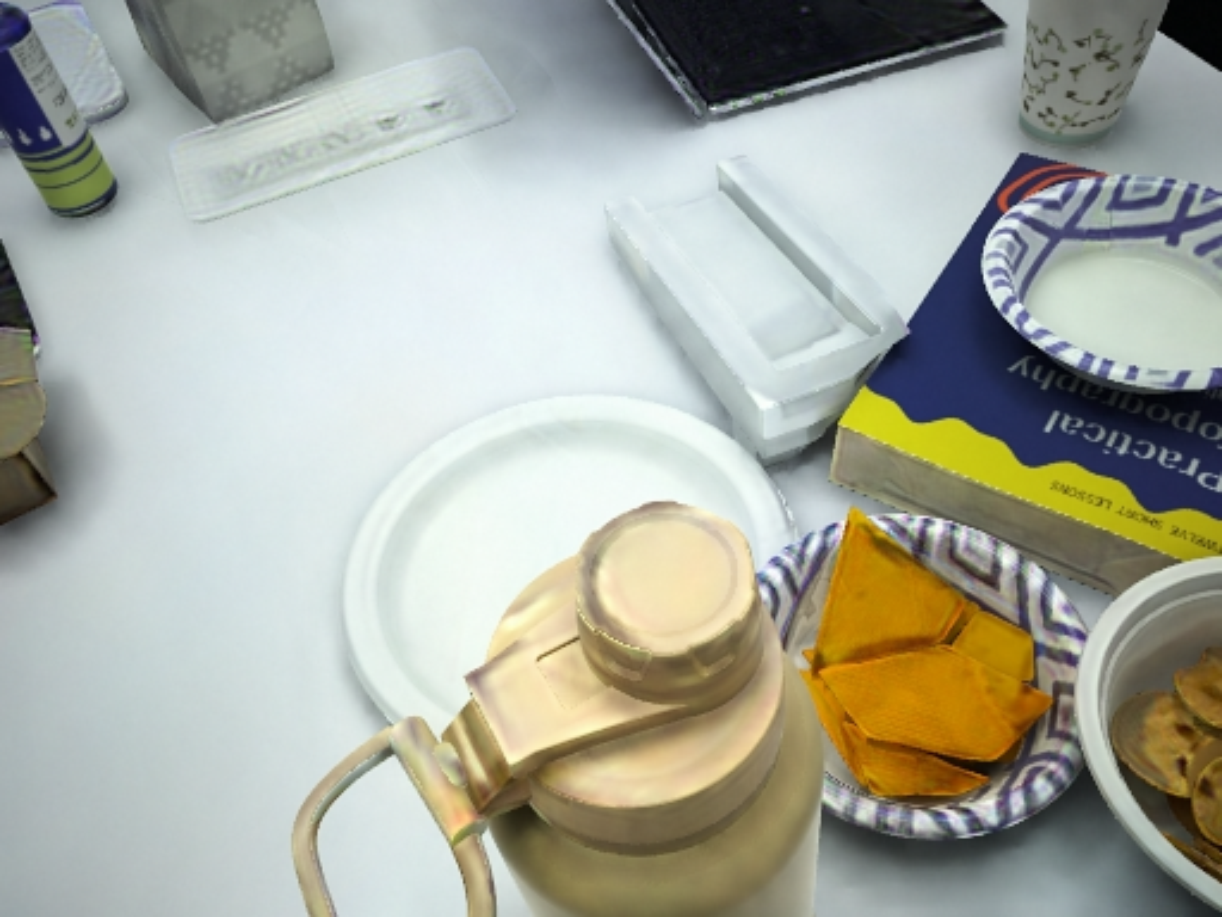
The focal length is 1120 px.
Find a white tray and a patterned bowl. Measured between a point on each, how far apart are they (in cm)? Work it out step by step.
White tray: at (736, 287), depth: about 64.4 cm
Patterned bowl: at (1070, 251), depth: about 59.2 cm
Gap across the image: about 17.1 cm
Depth gap = 64.4 - 59.2 = 5.2 cm
Total distance = sqrt(gap across the image^2 + depth gap^2) = sqrt(17.1^2 + 5.2^2) = 17.9 cm
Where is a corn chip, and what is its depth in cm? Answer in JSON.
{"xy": [900, 774], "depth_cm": 45.4}
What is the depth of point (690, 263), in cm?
66.7
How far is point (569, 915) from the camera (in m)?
0.272
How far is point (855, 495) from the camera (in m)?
0.572
